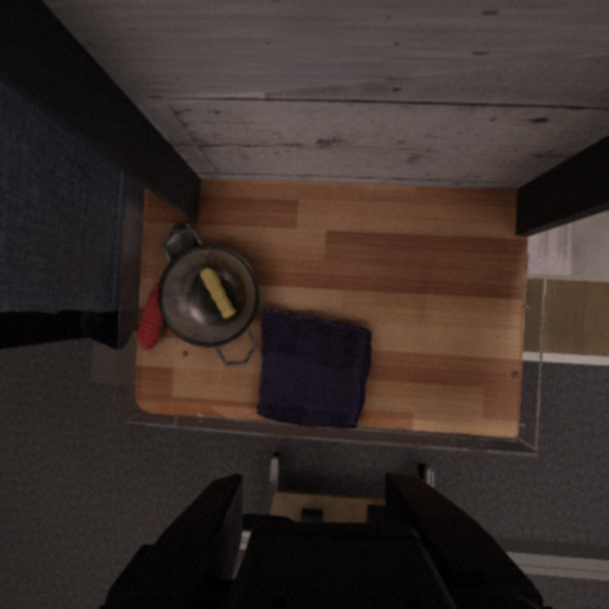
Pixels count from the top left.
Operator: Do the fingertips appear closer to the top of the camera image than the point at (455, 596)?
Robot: Yes.
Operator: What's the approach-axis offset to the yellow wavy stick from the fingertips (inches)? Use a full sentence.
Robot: Ignoring sideways offset, the yellow wavy stick is ahead of the fingertips along the gripper's pointing direction by 6.9 inches.
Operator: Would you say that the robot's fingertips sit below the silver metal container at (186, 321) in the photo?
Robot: Yes.
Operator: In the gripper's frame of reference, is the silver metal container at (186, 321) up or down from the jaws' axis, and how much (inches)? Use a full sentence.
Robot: The up/down move of the end effector in its own frame that lines it up with the silver metal container at (186, 321) is 2.6 inches up.
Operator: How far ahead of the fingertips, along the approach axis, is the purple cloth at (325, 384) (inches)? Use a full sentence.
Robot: The along-axis distance from the fingertips to the purple cloth works out to 6.9 inches.
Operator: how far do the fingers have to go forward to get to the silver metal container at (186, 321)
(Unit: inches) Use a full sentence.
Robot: Depth-wise, along the approach, the silver metal container lies in front of the fingers by 7.1 inches.
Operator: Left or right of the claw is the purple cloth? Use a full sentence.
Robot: Horizontally, the purple cloth is offset from the gripper to the right.
